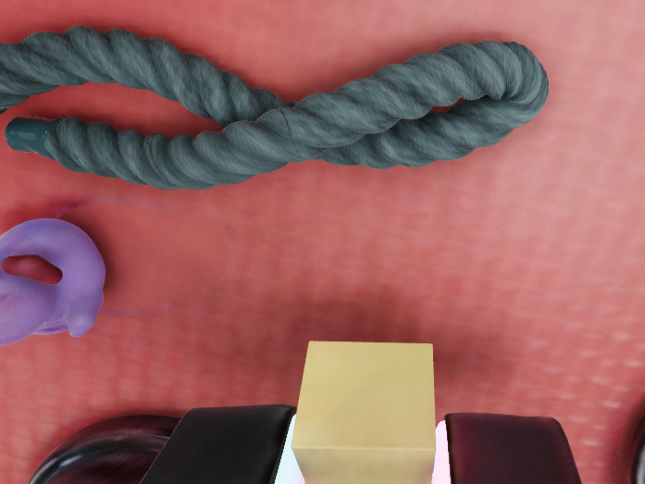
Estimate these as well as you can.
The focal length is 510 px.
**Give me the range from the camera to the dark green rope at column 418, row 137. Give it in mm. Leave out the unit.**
115

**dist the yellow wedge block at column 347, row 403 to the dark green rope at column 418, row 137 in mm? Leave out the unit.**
63

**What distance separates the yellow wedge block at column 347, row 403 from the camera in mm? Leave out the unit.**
118

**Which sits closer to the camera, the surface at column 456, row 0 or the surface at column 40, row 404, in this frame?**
surface at column 456, row 0

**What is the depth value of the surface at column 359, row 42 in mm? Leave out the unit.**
118

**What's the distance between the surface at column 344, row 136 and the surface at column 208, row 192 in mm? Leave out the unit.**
50

